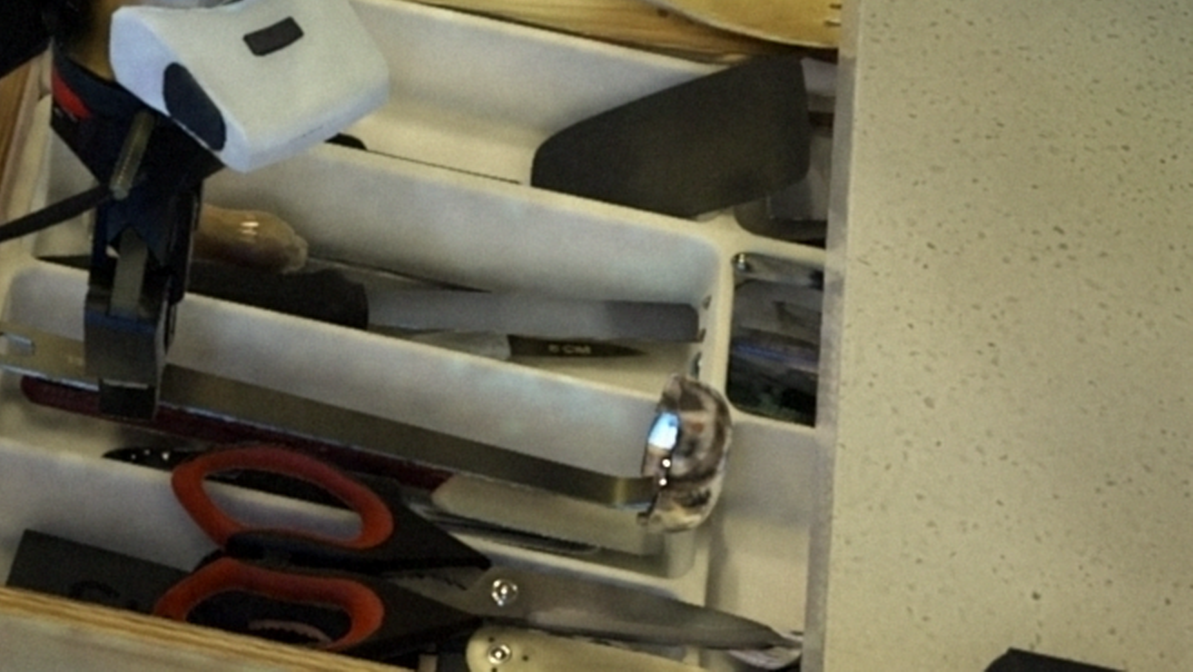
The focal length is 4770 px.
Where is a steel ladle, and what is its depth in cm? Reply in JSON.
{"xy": [678, 485], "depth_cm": 171.6}
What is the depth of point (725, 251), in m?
1.855
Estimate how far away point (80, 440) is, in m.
1.789
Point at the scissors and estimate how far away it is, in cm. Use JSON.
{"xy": [520, 591], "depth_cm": 170.0}
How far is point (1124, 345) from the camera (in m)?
1.695
